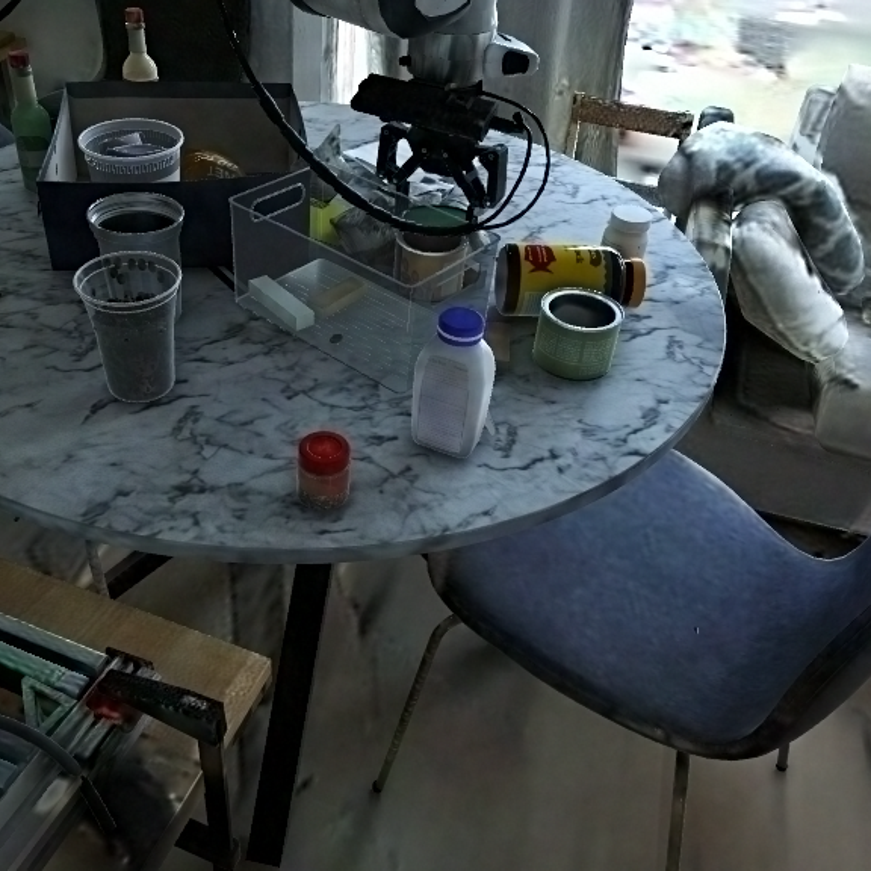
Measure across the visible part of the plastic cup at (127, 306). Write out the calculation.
Physical size ≈ 14.4 cm
Edge pixels: (127, 251), (127, 401)
Apparent size = 401 − 251 = 150 px
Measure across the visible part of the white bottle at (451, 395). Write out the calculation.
Physical size ≈ 6.9 cm
Edge pixels: (413, 390), (489, 401)
Apparent size = √((489 − 413)² + (401 − 390)²) = 77 px
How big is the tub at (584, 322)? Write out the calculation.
Physical size ≈ 8.0 cm
Edge pixels: (538, 324), (615, 343)
Apparent size = √((615 − 538)² + (343 − 324)²) = 79 px
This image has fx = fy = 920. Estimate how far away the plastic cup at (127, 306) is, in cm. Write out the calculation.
Distance from the camera = focal length × physical size ÷ apparent size = 920 × 14.4 ÷ 150 = 88.3 cm
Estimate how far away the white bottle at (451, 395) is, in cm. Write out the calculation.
Distance from the camera = focal length × physical size ÷ apparent size = 920 × 6.9 ÷ 77 = 82.4 cm
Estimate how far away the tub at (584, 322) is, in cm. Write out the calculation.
Distance from the camera = focal length × physical size ÷ apparent size = 920 × 8.0 ÷ 79 = 93.2 cm
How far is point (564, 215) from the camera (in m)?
1.26
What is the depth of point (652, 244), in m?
1.21
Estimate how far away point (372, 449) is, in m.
0.85
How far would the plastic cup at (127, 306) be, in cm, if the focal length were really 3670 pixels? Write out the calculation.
Distance from the camera = focal length × physical size ÷ apparent size = 3670 × 14.4 ÷ 150 = 352.3 cm
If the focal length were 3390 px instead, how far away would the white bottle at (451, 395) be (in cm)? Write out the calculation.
Distance from the camera = focal length × physical size ÷ apparent size = 3390 × 6.9 ÷ 77 = 303.8 cm
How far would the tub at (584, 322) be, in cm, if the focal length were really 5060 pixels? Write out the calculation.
Distance from the camera = focal length × physical size ÷ apparent size = 5060 × 8.0 ÷ 79 = 512.4 cm
